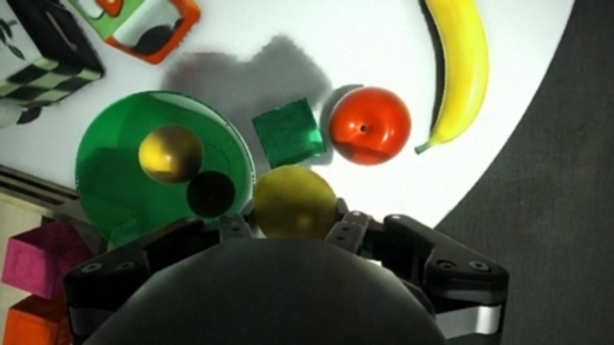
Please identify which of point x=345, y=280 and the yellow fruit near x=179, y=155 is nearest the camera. point x=345, y=280
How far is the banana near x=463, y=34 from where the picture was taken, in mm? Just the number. 239
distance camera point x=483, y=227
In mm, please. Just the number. 1077
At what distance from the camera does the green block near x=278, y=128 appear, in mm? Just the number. 245
